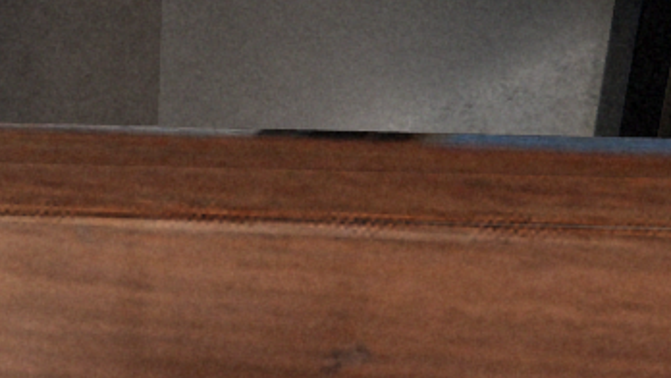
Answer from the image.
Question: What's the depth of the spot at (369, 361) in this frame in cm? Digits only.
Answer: 20.7

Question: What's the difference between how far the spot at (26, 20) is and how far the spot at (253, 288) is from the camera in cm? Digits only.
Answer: 59.7

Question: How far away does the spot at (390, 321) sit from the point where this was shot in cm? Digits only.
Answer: 20.5

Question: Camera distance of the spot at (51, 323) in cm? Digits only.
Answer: 20.2

